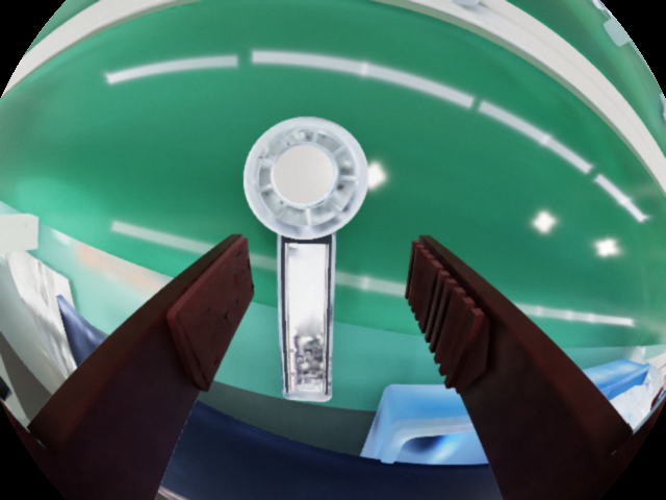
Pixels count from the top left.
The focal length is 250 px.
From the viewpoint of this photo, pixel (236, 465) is 0.107 m away.
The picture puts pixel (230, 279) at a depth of 0.061 m.
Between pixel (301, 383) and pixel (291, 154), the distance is 0.124 m.
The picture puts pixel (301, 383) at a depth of 0.134 m.
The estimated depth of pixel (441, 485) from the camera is 0.111 m.
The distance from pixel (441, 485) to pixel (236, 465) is 0.141 m.
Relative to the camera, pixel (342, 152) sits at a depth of 0.108 m.
